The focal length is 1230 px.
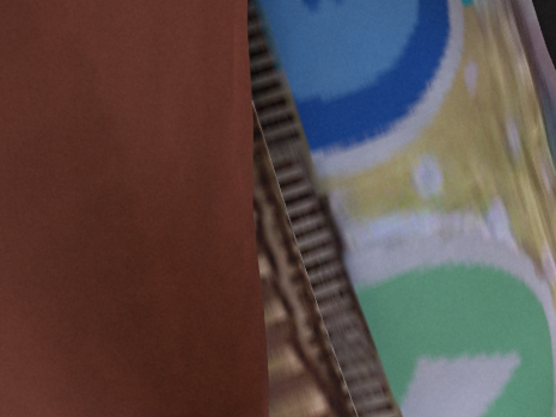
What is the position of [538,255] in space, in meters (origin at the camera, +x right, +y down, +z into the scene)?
(0.047, 0.008, 0.226)

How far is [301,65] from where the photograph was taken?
19.2 cm

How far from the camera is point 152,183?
0.16 metres

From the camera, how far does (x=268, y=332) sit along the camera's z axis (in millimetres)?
191

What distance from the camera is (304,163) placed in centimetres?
19.4

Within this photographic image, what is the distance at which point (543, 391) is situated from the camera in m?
0.22

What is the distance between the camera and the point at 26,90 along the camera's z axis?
158 mm

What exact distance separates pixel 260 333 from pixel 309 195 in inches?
1.56

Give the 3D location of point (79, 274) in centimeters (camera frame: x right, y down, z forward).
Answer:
(-2.5, 0.8, 15.7)

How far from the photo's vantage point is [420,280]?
7.98 inches

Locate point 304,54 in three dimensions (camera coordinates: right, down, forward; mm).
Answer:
(4, -24, 192)

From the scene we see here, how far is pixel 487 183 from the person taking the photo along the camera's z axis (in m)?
0.21

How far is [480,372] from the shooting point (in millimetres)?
207
